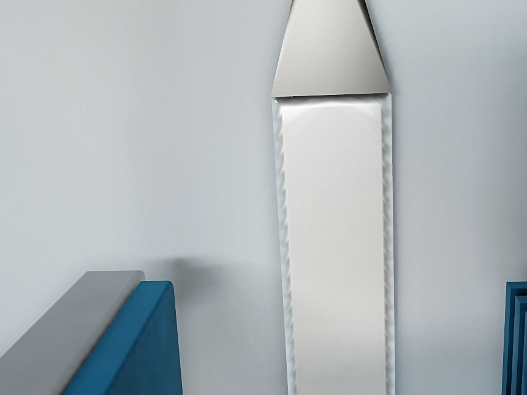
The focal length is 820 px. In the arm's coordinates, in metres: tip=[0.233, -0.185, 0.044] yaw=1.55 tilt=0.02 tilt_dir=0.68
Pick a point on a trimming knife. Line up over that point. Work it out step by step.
Trimming knife: at (325, 38)
Where the gripper would land: (339, 328)
Gap right in the picture ≈ -0.001 m
Gap up in the picture ≈ 0.032 m
Picture right, in the arm's axes = (cos(yaw), sin(yaw)) = (cos(1.55), sin(1.55)) = (0.021, 1.000)
Picture up, in the arm's axes = (-sin(yaw), cos(yaw)) = (-1.000, 0.021)
Move = gap right * picture right + gap up * picture up = -0.001 * (0.021, 1.000) + 0.032 * (-1.000, 0.021) = (-0.032, 0.000) m
Target = tip + move = (0.233, -0.185) + (-0.032, 0.000) = (0.201, -0.185) m
Length of the move = sqrt((-0.032)^2 + 0.000^2) = 0.032 m
Lined up already (within 0.02 m)? 0.032 >= 0.02, so no
